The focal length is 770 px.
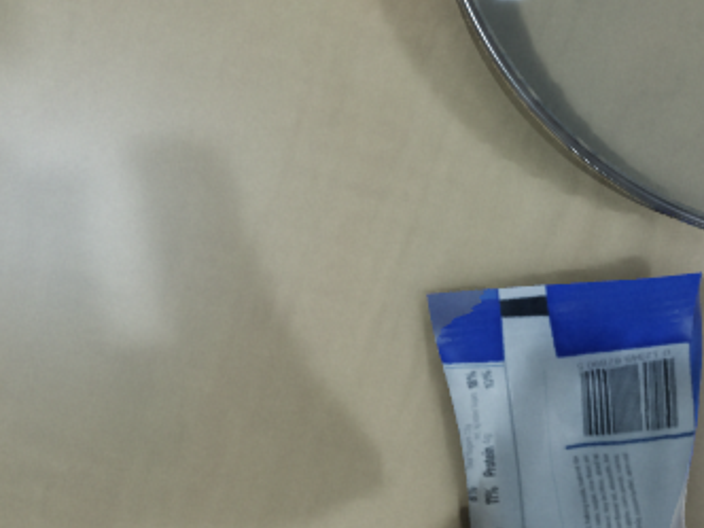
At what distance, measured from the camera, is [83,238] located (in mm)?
226

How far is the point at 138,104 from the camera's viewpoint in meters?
0.224

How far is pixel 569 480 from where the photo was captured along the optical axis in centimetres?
20.1

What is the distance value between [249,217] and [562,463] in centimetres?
11.0

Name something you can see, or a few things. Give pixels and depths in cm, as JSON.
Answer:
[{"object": "blue white packet", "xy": [550, 357], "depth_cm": 20.3}]

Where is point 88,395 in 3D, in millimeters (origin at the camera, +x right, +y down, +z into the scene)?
(-76, 38, 228)

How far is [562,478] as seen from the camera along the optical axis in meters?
0.201

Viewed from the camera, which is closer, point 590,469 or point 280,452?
point 590,469

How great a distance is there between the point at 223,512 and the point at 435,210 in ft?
0.347

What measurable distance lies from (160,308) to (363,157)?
0.073 m

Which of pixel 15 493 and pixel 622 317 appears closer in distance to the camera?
pixel 622 317

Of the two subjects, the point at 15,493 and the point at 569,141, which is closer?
the point at 569,141

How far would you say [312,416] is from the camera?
0.223 meters

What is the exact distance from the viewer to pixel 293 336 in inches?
8.77

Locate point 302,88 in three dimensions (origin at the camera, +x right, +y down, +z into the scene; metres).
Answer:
(-0.014, -0.050, 0.220)

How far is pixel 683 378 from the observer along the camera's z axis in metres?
0.198

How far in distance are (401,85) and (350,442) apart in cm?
10.3

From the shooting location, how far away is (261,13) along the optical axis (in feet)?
0.721
